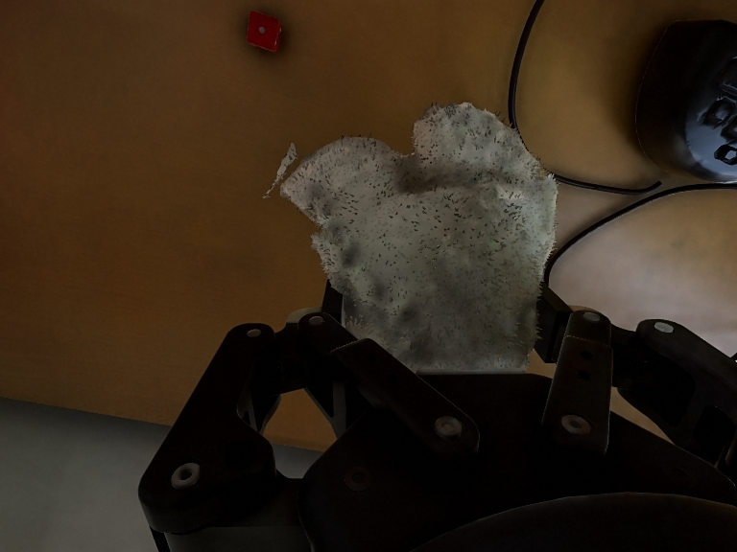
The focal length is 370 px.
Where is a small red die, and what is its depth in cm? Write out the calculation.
Location: (258, 33)
Endpoints: (248, 26), (281, 36)
Apparent size = √((281 - 248)² + (36 - 26)²) = 34 px
Real size ≈ 1.8 cm
Distance = focal length · real size / apparent size = 370 · 1.8 / 34 = 19.6 cm
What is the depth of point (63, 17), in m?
0.201
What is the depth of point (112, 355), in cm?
28.9
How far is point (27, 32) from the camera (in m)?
0.204
